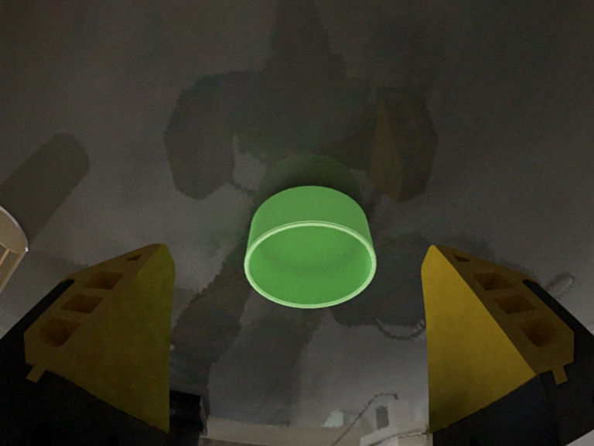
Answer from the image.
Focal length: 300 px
Query: Depth ordering question: the green lid @ (308, 237) in front of the surface at (458, 316) relative to the camera? Write 1 for yes and 0 for no.
Result: 0
Query: How far is it from the green lid @ (308, 237) over to the surface at (458, 316)? Use a full sentence.
Result: The estimated distance from the surface at (458, 316) to the green lid @ (308, 237) is 6 centimeters.
Query: Give me the range from the camera to the surface at (278, 218). Use a full sentence.
Result: Relative to the camera, the surface at (278, 218) sits at a depth of 9 centimeters.
Query: how much behind the surface at (483, 311) is the surface at (290, 225)
Use a full sentence.
Result: From the viewpoint, the surface at (290, 225) is farther than the surface at (483, 311) by approximately 3 centimeters.
Query: Checking: how far is the surface at (438, 285) from my camera right now? Use a full sentence.
Result: Relative to the camera, the surface at (438, 285) sits at a depth of 9 centimeters.
